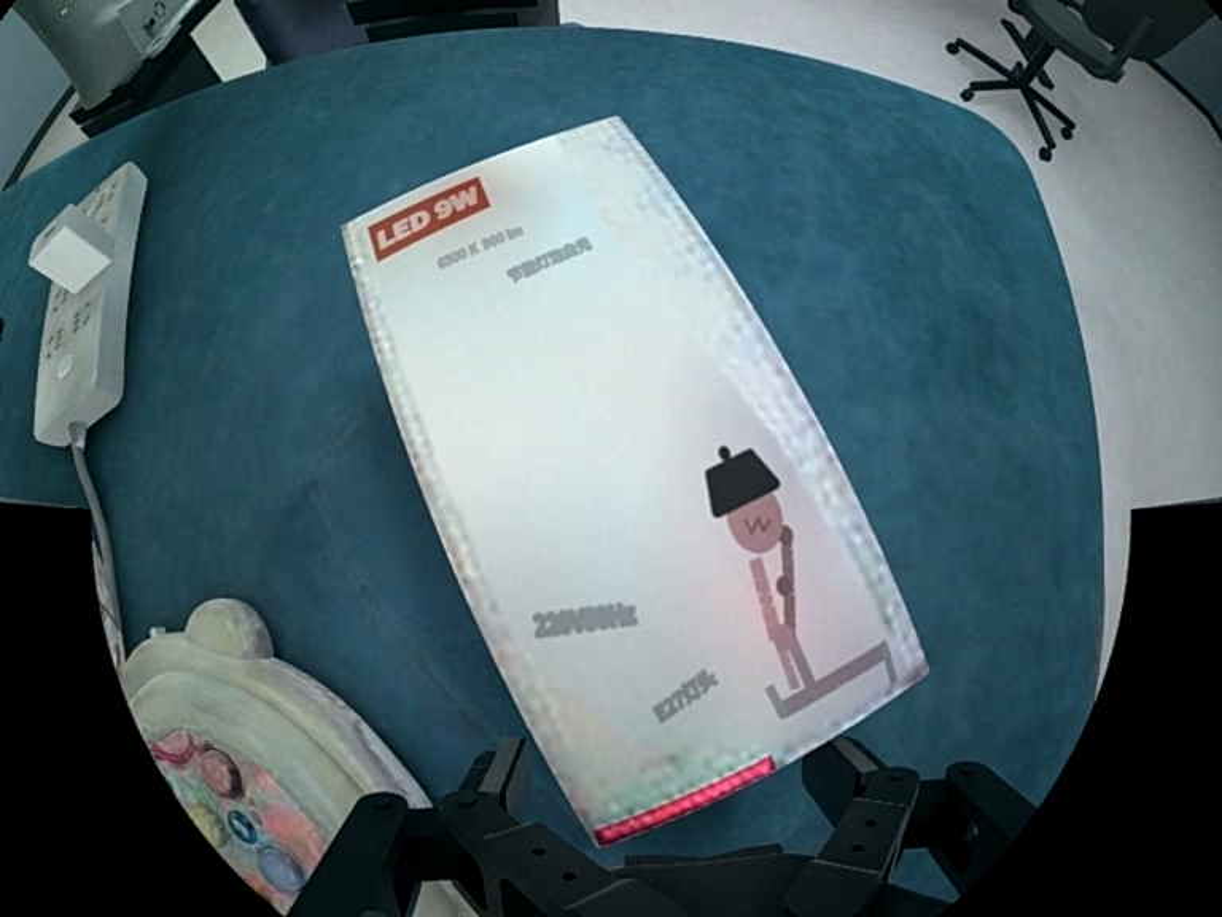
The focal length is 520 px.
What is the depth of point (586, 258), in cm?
14.1
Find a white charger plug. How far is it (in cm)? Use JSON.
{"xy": [73, 245], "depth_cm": 18.7}
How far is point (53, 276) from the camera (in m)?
0.190
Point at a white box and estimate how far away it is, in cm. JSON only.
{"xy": [649, 511], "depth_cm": 12.7}
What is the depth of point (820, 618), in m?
0.121
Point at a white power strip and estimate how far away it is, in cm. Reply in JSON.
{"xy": [91, 389], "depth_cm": 20.3}
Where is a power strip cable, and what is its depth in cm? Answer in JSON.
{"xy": [86, 486], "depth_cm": 20.6}
